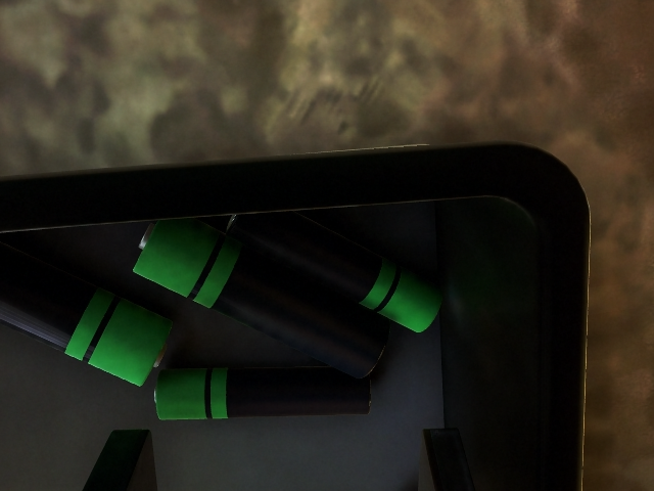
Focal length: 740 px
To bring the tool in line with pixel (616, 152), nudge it right.
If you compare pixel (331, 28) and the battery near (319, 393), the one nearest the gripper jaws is the battery near (319, 393).
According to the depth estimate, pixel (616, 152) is 15.1 cm from the camera.
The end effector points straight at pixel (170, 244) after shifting 2.0 cm to the left and 4.3 cm up.
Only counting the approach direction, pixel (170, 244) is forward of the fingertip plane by 0.5 cm.
